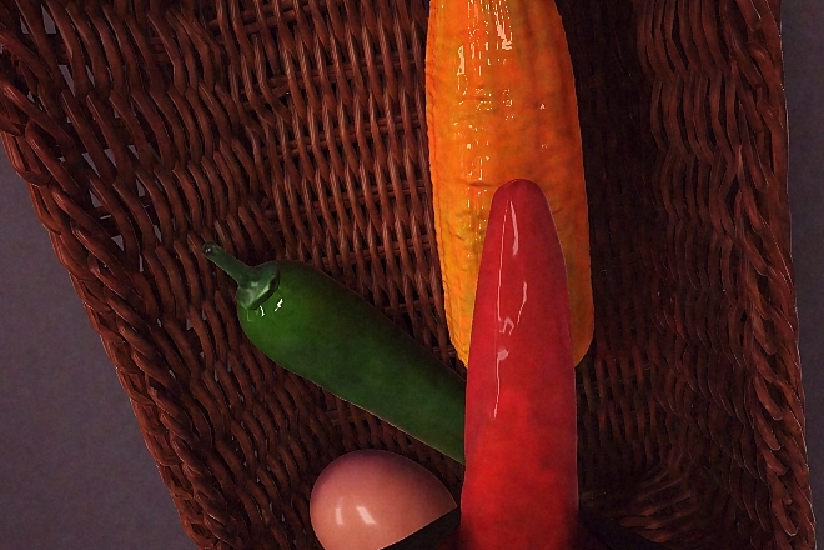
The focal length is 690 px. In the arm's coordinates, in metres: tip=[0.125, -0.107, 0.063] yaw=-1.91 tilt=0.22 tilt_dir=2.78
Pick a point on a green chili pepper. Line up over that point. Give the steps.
Green chili pepper: pixel (332, 358)
Where the gripper would land: (515, 365)
Gap right in the picture ~ -0.058 m
Gap up in the picture ~ 0.024 m
Picture right, in the arm's axes = (cos(yaw), sin(yaw)) = (cos(-1.91), sin(-1.91)) = (-0.333, -0.943)
Picture up, in the arm's axes = (-sin(yaw), cos(yaw)) = (0.943, -0.333)
Move = gap right * picture right + gap up * picture up = -0.058 * (-0.333, -0.943) + 0.024 * (0.943, -0.333) = (0.042, 0.047) m
New position = tip + move = (0.125, -0.107) + (0.042, 0.047) = (0.167, -0.060) m
Distance to move = sqrt(0.042**2 + 0.047**2) = 0.063 m
Lined up before moving (within 0.02 m)? 0.063 >= 0.02, so no
